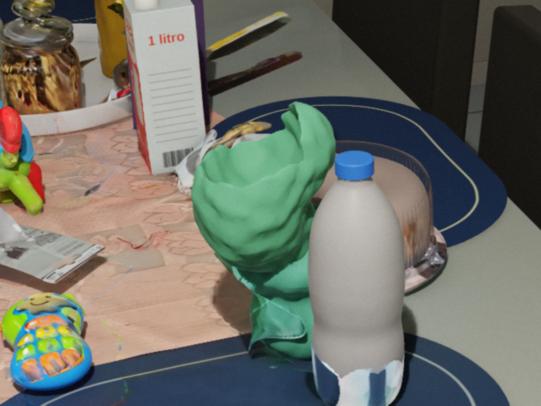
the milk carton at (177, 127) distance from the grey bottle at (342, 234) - 54 centimeters
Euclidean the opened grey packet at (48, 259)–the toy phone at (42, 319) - 14 centimeters
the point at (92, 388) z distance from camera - 116 centimeters
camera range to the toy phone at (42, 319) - 119 centimeters
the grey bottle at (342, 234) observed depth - 103 centimeters
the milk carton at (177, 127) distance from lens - 154 centimeters
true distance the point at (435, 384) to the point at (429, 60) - 75 centimeters
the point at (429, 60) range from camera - 181 centimeters
